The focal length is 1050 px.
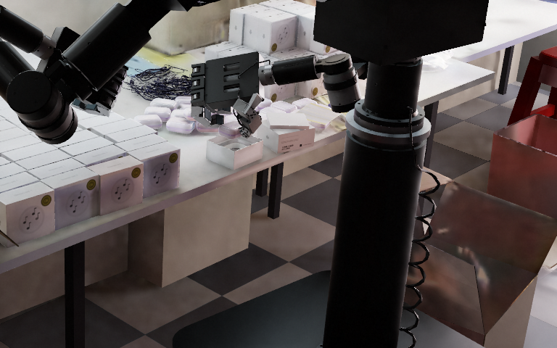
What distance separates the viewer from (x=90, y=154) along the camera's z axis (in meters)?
2.090

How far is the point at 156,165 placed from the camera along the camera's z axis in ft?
6.955

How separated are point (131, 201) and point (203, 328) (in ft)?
1.334

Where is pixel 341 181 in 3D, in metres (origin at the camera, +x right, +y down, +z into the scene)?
(0.124, 0.015, 2.068)

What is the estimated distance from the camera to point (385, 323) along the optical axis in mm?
2138

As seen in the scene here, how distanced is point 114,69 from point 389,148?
565mm

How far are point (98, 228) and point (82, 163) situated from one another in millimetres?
137

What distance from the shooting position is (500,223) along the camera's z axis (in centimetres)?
294.8

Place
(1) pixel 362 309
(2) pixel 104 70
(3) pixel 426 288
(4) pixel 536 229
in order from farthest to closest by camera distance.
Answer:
1. (4) pixel 536 229
2. (3) pixel 426 288
3. (1) pixel 362 309
4. (2) pixel 104 70

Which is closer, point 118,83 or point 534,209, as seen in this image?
point 118,83

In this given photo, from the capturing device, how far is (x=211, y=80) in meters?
2.206

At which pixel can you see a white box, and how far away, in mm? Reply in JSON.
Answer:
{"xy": [35, 173], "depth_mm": 1994}

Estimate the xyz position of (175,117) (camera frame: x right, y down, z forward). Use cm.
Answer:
(-24.3, -13.4, 247.6)

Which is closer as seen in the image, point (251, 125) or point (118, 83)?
point (118, 83)

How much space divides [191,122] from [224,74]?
286mm

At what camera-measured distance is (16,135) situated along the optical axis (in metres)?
2.147

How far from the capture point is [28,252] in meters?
1.898

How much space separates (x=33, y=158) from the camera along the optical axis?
6.742ft
